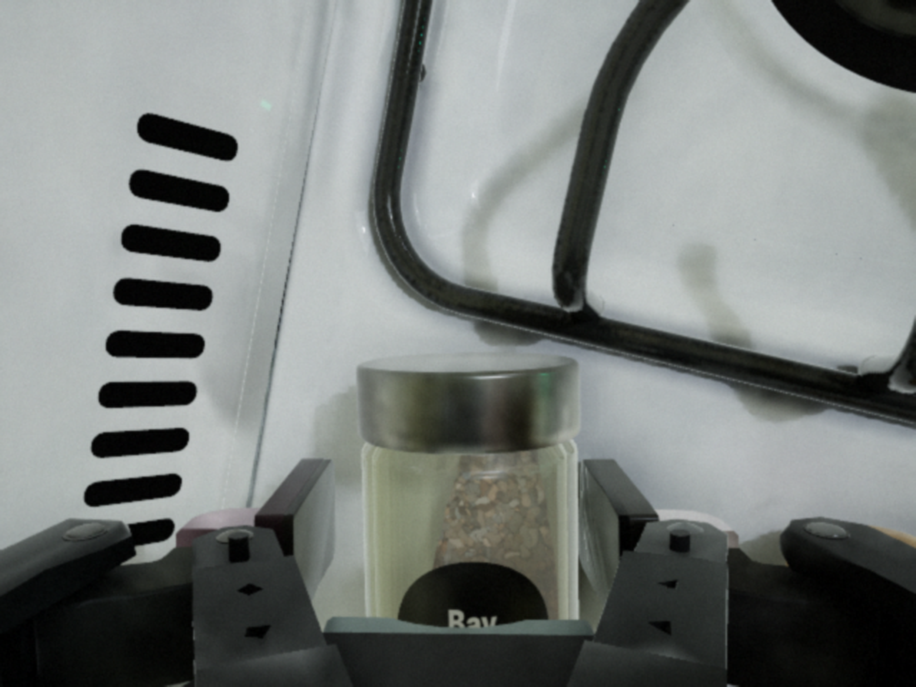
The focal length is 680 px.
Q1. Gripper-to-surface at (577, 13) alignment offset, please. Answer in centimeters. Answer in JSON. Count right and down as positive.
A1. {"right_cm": 3.0, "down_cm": -11.3}

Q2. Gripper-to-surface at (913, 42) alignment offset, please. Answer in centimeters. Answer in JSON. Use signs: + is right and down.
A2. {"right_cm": 12.7, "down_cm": -11.3}

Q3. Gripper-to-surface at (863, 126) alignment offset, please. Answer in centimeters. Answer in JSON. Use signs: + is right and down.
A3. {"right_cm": 8.8, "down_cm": -8.1}

